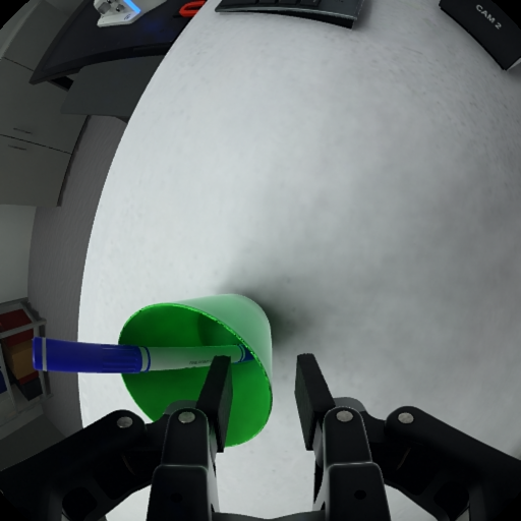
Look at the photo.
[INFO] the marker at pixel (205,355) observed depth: 12.3 centimeters
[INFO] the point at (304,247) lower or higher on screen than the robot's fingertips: higher
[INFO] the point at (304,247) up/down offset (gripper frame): up by 5.7 centimeters
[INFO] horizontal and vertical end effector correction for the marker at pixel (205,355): left by 3.2 centimeters and up by 0.0 centimeters
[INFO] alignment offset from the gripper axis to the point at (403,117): right by 10.2 centimeters and up by 15.4 centimeters
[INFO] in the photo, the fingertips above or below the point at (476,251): below
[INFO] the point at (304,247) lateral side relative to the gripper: right
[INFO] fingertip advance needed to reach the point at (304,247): 5.7 centimeters
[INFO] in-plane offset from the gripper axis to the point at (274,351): right by 0.8 centimeters and down by 1.7 centimeters
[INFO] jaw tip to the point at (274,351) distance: 6.2 centimeters
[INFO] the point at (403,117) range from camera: 13.1 centimeters
